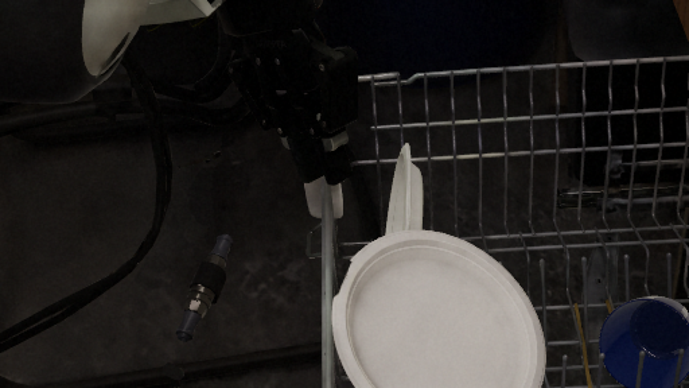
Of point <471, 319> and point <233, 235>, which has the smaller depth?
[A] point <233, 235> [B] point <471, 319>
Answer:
B
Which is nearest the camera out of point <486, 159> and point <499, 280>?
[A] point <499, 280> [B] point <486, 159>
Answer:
A
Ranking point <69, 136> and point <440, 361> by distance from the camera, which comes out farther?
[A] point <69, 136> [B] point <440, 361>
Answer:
A
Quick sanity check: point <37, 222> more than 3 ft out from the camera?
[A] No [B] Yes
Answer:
B
